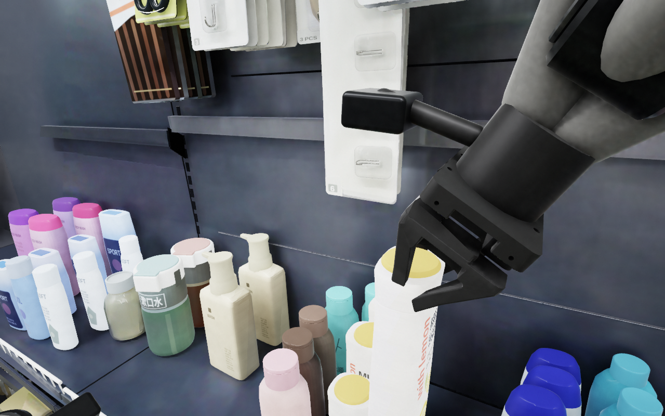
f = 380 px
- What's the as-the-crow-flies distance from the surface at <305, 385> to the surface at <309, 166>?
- About 332 millimeters.
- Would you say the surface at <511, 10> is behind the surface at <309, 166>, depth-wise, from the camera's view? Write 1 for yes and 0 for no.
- 0
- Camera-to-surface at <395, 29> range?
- About 359 millimeters.
